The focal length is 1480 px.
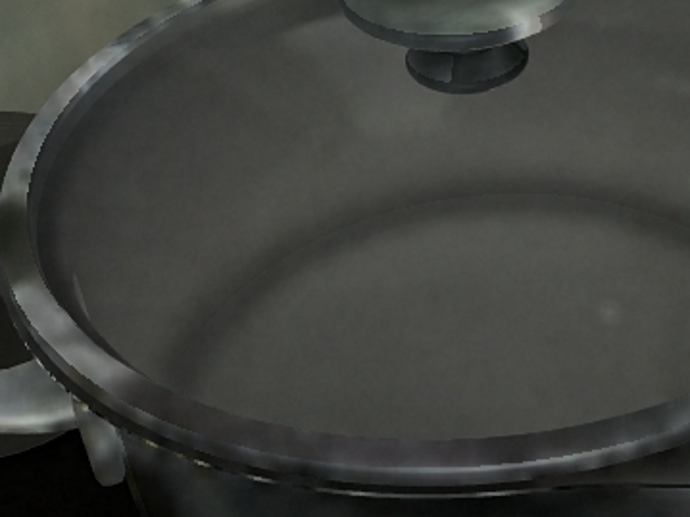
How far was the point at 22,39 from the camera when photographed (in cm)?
103.3

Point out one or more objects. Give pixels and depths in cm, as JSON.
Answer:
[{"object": "clear glass saucepan lid", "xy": [517, 248], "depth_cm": 27.3}]

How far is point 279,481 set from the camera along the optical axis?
260 mm

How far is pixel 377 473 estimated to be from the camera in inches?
9.87

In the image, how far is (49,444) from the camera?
39.8 centimetres
